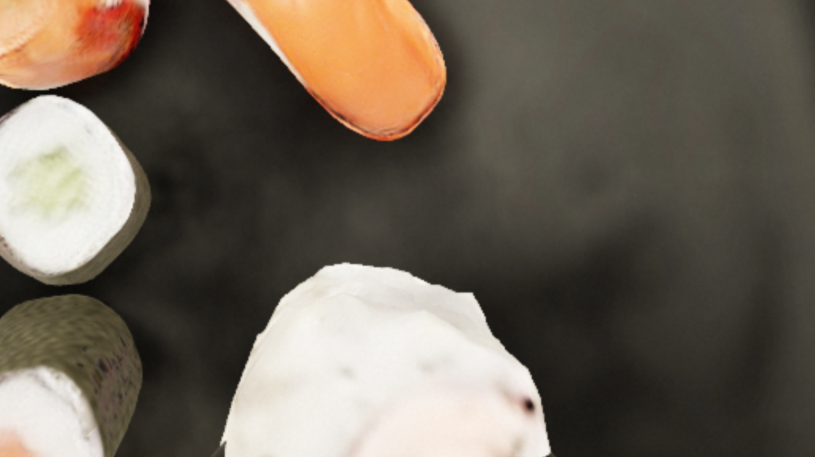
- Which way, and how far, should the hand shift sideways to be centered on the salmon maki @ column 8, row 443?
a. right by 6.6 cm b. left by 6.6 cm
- b.
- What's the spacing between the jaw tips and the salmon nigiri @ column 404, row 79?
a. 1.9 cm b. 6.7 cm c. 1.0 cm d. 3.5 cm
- b.
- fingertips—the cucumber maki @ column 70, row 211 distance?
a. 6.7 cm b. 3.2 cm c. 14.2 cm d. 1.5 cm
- a.
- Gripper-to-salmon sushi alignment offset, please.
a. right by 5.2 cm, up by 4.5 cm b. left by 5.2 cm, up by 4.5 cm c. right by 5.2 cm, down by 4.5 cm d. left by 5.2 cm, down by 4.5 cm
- b.
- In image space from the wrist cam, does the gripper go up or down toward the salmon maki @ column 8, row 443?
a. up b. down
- b.
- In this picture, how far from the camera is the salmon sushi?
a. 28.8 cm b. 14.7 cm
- b.
